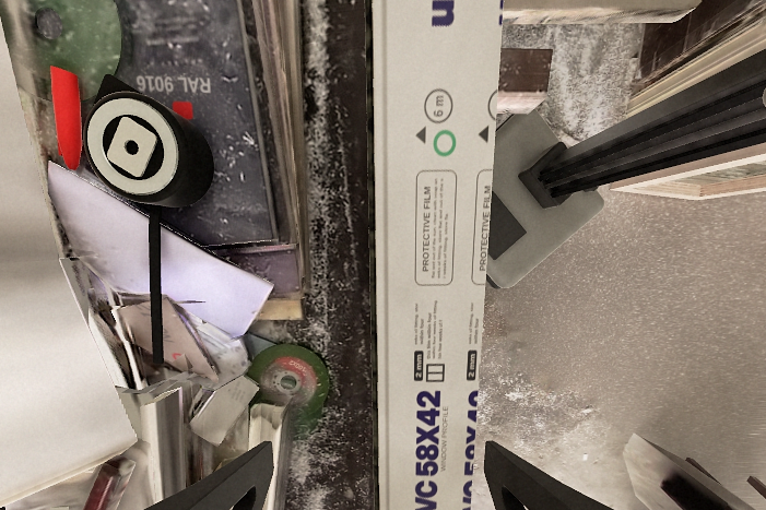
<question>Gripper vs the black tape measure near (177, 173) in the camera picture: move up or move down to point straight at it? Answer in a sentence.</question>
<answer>For the fingers to point right at the black tape measure near (177, 173), the wrist-cam view says move up.</answer>
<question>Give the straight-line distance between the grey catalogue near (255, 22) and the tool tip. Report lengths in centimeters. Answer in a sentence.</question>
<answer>The separation between the fingertips and the grey catalogue near (255, 22) measures 25.9 cm.</answer>
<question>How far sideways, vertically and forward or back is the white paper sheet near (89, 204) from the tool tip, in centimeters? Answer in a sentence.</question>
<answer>In the tool frame, the white paper sheet near (89, 204) is offset from the fingertips by 18.6 cm to the left, 10.7 cm up and 8.4 cm forward.</answer>
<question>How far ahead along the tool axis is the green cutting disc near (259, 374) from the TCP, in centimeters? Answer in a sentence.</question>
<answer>The green cutting disc near (259, 374) lies ahead of the gripper tips, along the gripper axis, by 16.4 cm.</answer>
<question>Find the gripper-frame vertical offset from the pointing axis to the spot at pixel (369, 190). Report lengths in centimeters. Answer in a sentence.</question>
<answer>The up/down move of the end effector in its own frame that lines it up with the spot at pixel (369, 190) is 10.8 cm up.</answer>
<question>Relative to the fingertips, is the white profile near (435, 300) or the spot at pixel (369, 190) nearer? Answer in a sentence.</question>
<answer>Of the two candidates, the white profile near (435, 300) and the spot at pixel (369, 190), the one nearest the TCP is the white profile near (435, 300).</answer>
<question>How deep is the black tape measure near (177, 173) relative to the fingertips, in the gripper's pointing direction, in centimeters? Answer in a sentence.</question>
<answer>Along where the gripper points, the separation between its tips and the black tape measure near (177, 173) is 6.8 cm.</answer>
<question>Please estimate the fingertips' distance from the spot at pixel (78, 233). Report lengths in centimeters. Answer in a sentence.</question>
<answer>The Euclidean distance from the gripper fingertips to the spot at pixel (78, 233) is 24.5 cm.</answer>
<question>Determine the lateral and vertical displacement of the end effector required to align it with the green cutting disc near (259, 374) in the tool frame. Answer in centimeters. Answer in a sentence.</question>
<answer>To line the gripper up with the green cutting disc near (259, 374) in its own frame, it should move 12.5 cm to the left and 5.1 cm down.</answer>
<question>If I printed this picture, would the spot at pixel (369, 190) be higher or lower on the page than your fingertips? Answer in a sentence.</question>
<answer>The spot at pixel (369, 190) is higher in the picture.</answer>
